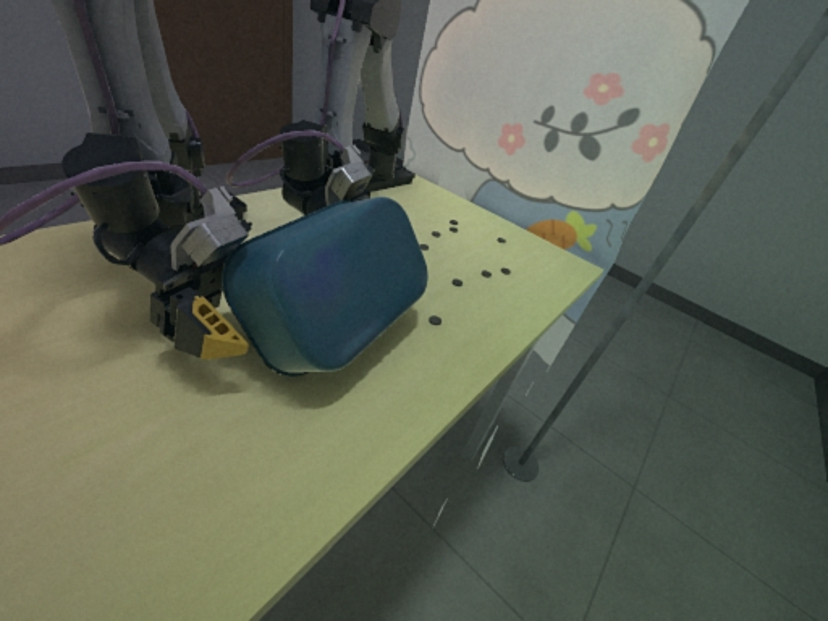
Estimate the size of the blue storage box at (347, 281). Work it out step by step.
Actual size: about 23.2 cm
Opposite edges: (241, 327), (420, 250)
Apparent size = sqrt((420 - 241)^2 + (327 - 250)^2) = 195 px
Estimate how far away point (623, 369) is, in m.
1.76
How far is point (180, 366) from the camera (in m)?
0.41
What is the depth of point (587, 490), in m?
1.23
